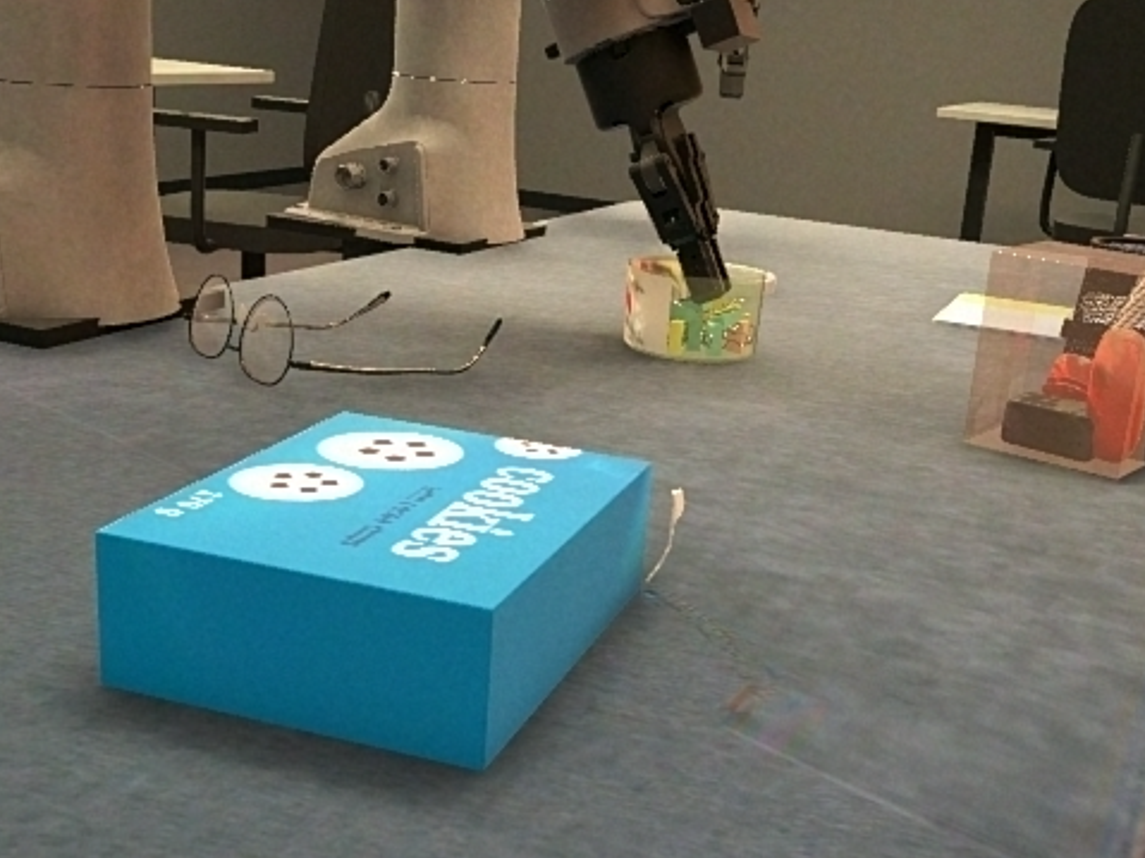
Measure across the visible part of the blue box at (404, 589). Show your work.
True span ≈ 17.6 cm
Opposite edges: (95, 538), (609, 623)
Apparent span = √((609 - 95)² + (623 - 538)²) = 521 px
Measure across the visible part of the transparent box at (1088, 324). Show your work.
True span ≈ 12.5 cm
Opposite edges: (1066, 466), (1100, 248)
Apparent span = √((1100 - 1066)² + (466 - 248)²) = 221 px
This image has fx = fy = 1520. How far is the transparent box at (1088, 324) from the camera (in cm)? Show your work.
Depth = focal length · true span / apparent span = 1520 · 12.5 / 221 = 86.0 cm
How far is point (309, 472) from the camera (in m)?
0.536
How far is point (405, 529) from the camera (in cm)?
48.7
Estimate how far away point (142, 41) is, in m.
0.918
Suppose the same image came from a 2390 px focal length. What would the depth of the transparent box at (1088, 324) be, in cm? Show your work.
Depth = focal length · true span / apparent span = 2390 · 12.5 / 221 = 135.2 cm
